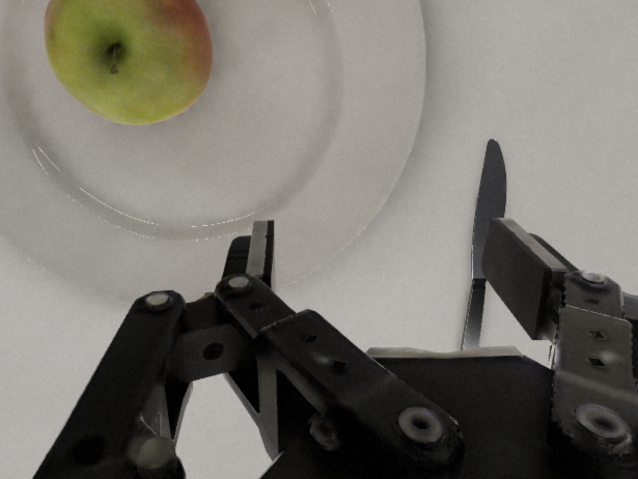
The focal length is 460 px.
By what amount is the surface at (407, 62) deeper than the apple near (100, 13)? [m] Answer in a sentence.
That's about 0.061m.
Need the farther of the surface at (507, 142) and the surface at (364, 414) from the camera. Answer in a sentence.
The surface at (507, 142) is the farther one.
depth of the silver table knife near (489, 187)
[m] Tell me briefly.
Roughly 0.278m from the viewpoint.
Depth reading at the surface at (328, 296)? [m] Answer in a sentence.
The surface at (328, 296) sits about 0.307m away.
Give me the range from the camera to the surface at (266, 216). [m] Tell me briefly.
0.262m or so.
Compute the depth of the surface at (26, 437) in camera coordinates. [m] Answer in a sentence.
The surface at (26, 437) sits about 0.344m away.
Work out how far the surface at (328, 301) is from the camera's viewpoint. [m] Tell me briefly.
Depth: 0.308m.
